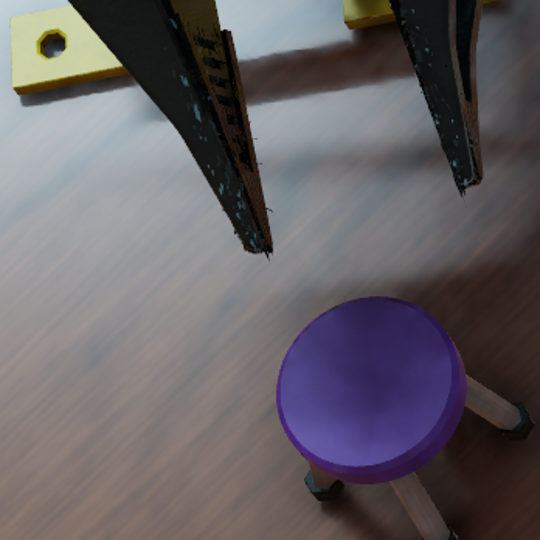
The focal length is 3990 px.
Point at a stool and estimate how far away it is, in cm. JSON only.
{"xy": [332, 394], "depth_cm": 96.3}
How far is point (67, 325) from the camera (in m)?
1.054
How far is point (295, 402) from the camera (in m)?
0.965
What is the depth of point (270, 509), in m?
1.015
